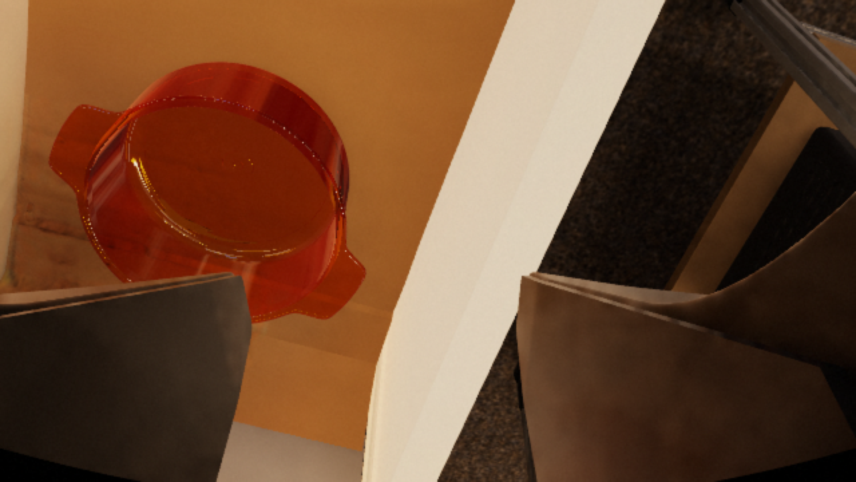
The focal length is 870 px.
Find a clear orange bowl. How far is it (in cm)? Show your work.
Pixel: (178, 149)
Endpoints: (81, 220), (348, 177)
Apparent size = √((348 - 81)² + (220 - 177)²) = 270 px
Real size ≈ 8.7 cm
Distance = focal length × real size / apparent size = 870 × 8.7 / 270 = 28.0 cm
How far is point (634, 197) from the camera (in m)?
0.802
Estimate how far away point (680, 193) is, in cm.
79.9
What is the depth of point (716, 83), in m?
0.741
